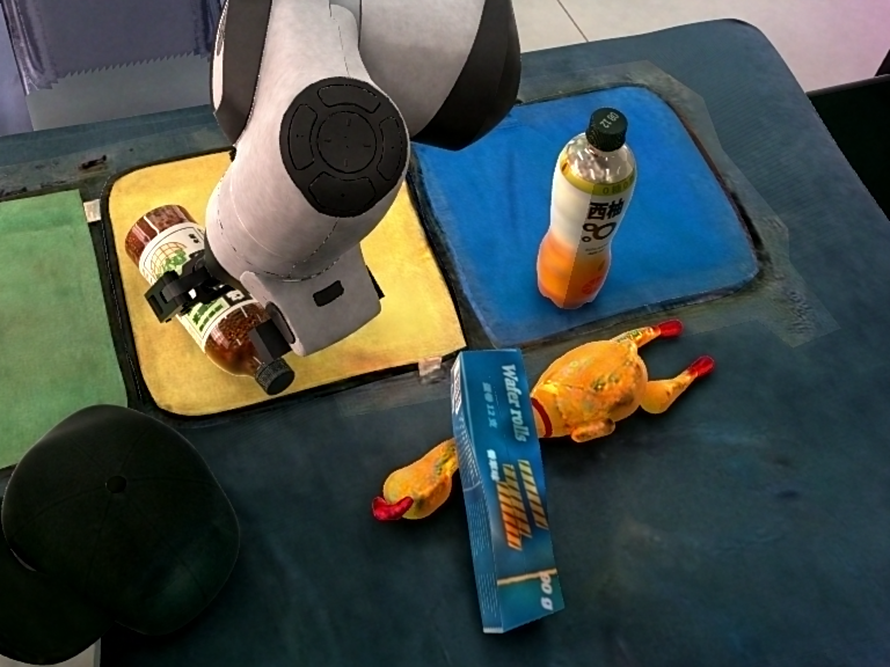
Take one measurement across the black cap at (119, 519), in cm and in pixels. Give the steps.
Actual size ≈ 16.5 cm
Endpoints: (119, 405), (119, 624)
Apparent size = 624 − 405 = 219 px
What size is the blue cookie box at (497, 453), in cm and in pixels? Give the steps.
Actual size ≈ 20.9 cm
Endpoints: (482, 350), (524, 623)
Apparent size = √((524 − 482)² + (623 − 350)²) = 276 px
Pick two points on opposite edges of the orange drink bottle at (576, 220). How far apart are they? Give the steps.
Actual size ≈ 5.7 cm
Endpoints: (550, 214), (616, 231)
Apparent size = √((616 − 550)² + (231 − 214)²) = 68 px
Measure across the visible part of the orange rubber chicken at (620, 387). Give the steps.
Actual size ≈ 6.6 cm
Endpoints: (602, 340), (631, 413)
Apparent size = √((631 − 602)² + (413 − 340)²) = 79 px
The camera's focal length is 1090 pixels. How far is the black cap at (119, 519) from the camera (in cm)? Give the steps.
Depth = focal length × actual size / apparent size = 1090 × 16.5 / 219 = 82.1 cm
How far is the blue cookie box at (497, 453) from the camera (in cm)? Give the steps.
Depth = focal length × actual size / apparent size = 1090 × 20.9 / 276 = 82.5 cm
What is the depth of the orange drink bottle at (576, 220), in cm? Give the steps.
Depth = focal length × actual size / apparent size = 1090 × 5.7 / 68 = 91.4 cm
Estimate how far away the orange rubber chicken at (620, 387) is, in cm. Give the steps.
Depth = focal length × actual size / apparent size = 1090 × 6.6 / 79 = 91.1 cm
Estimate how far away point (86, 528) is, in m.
0.750
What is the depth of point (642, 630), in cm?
84.1
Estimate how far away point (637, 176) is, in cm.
109.7
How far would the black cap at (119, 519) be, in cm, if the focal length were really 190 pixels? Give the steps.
Depth = focal length × actual size / apparent size = 190 × 16.5 / 219 = 14.3 cm
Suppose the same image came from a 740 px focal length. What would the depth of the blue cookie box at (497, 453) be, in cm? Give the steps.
Depth = focal length × actual size / apparent size = 740 × 20.9 / 276 = 56.0 cm
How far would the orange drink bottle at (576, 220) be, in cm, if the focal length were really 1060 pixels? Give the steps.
Depth = focal length × actual size / apparent size = 1060 × 5.7 / 68 = 88.9 cm
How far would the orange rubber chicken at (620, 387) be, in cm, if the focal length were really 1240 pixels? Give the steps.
Depth = focal length × actual size / apparent size = 1240 × 6.6 / 79 = 103.6 cm
